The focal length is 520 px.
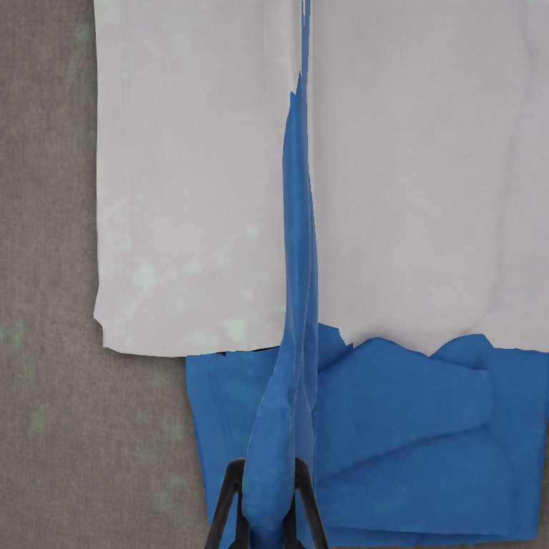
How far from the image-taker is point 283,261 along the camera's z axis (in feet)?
0.75

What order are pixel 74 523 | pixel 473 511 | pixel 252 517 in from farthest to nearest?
pixel 74 523 > pixel 473 511 > pixel 252 517

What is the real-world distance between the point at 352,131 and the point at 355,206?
28mm

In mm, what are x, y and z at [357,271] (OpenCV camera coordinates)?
(32, -1, 203)

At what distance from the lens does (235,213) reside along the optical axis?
22.9 cm

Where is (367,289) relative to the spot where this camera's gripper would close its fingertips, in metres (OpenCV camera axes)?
(0.037, -0.039, 0.081)

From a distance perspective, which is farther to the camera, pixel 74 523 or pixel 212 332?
pixel 74 523

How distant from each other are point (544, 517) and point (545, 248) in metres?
0.13

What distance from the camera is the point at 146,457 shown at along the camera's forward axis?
0.863 feet

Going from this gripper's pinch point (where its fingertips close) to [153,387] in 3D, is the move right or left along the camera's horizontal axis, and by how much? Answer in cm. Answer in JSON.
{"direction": "left", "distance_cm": 5.8}

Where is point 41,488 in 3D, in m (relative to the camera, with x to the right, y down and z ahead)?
(-0.126, 0.115, 0.282)

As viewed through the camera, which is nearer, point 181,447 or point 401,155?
point 401,155

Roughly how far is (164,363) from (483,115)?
0.580 feet

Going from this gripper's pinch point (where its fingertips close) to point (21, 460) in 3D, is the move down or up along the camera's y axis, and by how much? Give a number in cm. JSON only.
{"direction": "down", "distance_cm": 5.5}

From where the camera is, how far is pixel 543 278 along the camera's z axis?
0.691 ft

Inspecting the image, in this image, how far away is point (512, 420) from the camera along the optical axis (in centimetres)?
22.2

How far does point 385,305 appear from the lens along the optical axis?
20.6 centimetres

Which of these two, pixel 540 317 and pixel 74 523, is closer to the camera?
pixel 540 317

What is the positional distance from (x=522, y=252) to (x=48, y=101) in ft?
0.73

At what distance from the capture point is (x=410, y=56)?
19.4cm

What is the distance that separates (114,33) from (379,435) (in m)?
0.20

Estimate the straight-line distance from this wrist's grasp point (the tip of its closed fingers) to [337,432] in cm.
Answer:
9.3

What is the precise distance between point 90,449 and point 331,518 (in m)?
0.13

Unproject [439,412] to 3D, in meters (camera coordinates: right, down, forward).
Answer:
(0.069, 0.057, 0.218)

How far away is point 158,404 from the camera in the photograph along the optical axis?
257 millimetres

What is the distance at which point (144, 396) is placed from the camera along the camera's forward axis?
258 mm

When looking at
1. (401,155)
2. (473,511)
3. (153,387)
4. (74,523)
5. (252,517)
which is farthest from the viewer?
(74,523)
